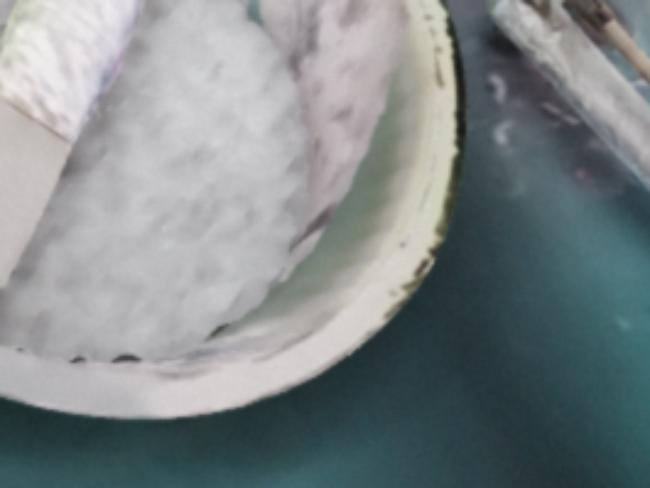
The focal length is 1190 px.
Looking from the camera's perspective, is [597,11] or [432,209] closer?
[432,209]

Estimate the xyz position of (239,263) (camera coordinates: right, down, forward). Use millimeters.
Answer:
(-17, 4, 231)

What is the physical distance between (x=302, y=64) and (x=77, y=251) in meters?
0.069

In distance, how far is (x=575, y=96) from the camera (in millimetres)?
279

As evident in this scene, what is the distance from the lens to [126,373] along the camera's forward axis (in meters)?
0.179

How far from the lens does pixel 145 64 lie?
241 millimetres

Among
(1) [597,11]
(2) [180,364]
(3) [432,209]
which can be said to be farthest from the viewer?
(1) [597,11]

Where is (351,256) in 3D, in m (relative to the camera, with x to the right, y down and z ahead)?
(0.005, 0.002, 0.220)

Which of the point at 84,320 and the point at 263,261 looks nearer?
the point at 84,320

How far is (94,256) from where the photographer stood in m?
0.216

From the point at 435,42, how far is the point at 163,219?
0.205ft

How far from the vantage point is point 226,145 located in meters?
0.240

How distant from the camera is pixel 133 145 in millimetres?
230

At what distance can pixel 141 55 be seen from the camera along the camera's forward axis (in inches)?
9.52

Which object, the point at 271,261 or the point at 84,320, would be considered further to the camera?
the point at 271,261

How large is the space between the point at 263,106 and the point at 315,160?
1.5 cm

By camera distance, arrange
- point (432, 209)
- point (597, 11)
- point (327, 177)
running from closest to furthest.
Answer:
point (432, 209)
point (327, 177)
point (597, 11)

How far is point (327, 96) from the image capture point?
0.817ft

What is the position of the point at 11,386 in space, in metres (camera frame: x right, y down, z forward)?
(-0.046, 0.021, 0.171)

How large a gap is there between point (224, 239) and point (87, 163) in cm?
3.0

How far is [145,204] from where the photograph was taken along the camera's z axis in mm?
226
